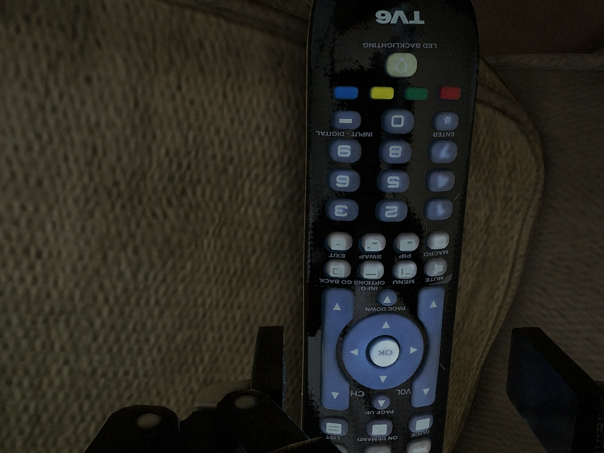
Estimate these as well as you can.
The surface at (324,190) vs the surface at (573,308): is the first one farther from the camera? Answer yes or no.
No.

Find the depth of the surface at (471,257).
9.2 inches.

Of the surface at (156,132) and the surface at (568,32), which has the smaller depth?
The surface at (156,132).

Is the surface at (238,104) less than 2.9 inches from the camera? Answer yes or no.
No.

Can you tell how far the surface at (292,292) is from the camera?
7.6 inches.

